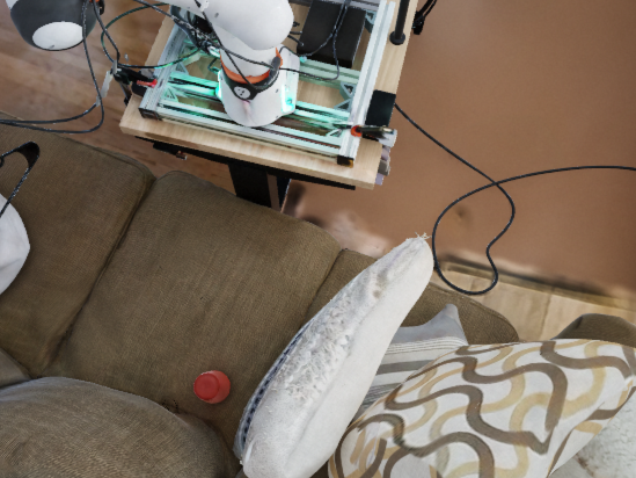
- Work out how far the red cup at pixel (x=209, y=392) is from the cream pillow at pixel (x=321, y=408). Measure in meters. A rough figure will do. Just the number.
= 0.4
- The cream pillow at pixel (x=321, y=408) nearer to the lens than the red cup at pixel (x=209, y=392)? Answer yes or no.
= Yes.
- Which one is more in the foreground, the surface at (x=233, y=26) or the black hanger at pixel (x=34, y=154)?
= surface at (x=233, y=26)
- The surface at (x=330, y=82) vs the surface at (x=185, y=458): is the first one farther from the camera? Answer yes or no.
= Yes.
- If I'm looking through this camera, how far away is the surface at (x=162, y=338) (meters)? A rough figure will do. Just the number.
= 1.4
